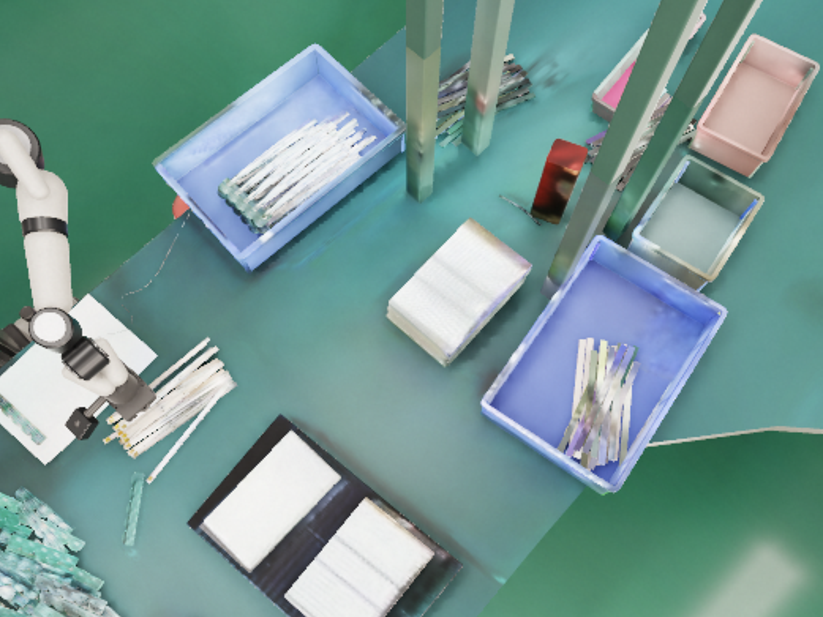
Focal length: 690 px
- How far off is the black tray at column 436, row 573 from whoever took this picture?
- 1.20 m
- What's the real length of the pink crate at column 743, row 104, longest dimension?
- 0.29 m
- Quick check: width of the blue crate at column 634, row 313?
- 0.29 m
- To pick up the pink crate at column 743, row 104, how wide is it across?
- 0.16 m
